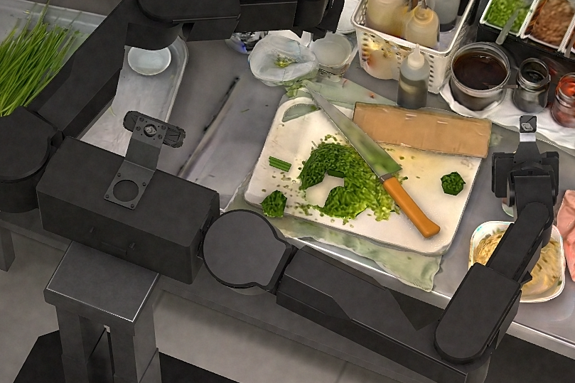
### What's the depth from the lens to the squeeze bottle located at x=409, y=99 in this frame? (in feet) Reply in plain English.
The depth is 14.4 feet.

